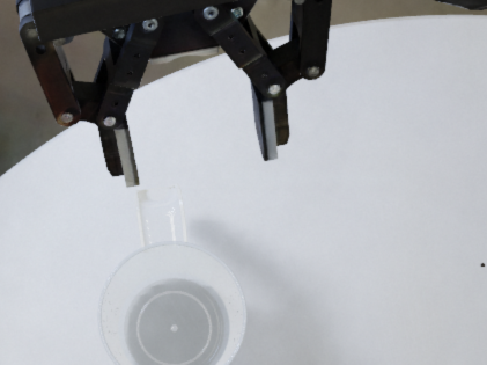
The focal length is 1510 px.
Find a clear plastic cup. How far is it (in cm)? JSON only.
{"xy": [168, 280], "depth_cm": 92.9}
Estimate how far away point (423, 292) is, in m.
0.926
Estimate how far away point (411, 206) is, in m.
0.937
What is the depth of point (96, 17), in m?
0.536
